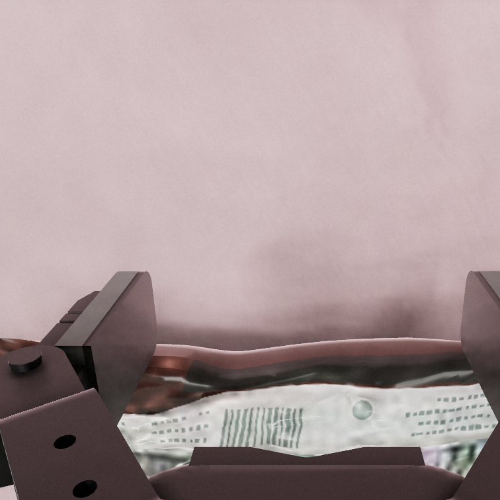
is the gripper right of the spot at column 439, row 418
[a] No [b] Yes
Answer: a
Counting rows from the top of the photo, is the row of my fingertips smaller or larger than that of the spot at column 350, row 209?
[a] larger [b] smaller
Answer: a
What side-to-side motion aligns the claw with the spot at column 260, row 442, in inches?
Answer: Left: 0.6 in
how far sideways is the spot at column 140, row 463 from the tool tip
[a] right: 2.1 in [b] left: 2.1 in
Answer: b
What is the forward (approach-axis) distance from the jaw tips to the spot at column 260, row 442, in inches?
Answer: 0.3 in
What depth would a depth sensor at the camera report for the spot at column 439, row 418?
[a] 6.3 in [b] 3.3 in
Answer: a
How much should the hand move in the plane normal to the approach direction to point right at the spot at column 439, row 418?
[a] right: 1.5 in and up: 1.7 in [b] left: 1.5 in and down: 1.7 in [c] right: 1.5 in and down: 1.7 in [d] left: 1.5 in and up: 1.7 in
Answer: c
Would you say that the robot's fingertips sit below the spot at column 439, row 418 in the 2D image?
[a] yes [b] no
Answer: b
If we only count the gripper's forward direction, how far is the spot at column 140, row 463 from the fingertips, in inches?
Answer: 0.4 in
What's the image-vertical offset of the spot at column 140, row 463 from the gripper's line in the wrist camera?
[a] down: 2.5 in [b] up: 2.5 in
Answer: a
